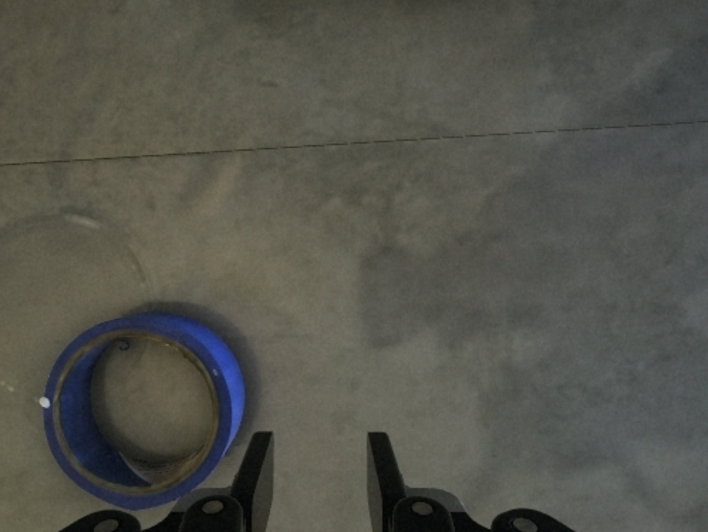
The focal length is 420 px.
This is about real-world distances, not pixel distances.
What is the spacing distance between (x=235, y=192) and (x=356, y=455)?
155 mm

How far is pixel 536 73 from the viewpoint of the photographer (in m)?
0.221

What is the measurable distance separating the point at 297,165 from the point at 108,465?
0.605 feet

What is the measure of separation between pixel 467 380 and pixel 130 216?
0.200 m

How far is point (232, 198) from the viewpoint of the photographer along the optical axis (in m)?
0.217

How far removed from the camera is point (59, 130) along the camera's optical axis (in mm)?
212

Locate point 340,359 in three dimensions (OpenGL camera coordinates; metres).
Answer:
(-0.008, -0.050, -0.223)

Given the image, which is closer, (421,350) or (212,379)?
(212,379)

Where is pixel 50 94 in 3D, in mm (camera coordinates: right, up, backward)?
(-164, 92, -212)

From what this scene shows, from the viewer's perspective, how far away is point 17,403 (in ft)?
0.711

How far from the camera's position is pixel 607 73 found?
0.223 meters

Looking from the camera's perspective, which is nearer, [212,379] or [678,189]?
[212,379]

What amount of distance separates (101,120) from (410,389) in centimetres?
21.9

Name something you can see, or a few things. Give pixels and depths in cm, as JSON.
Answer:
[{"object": "blue masking tape", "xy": [71, 437], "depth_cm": 20.0}]

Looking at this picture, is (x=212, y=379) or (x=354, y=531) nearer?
(x=212, y=379)

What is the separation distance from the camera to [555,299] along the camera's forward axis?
0.741ft

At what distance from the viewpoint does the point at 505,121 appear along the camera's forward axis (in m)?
0.222

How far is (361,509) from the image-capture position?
0.226 metres
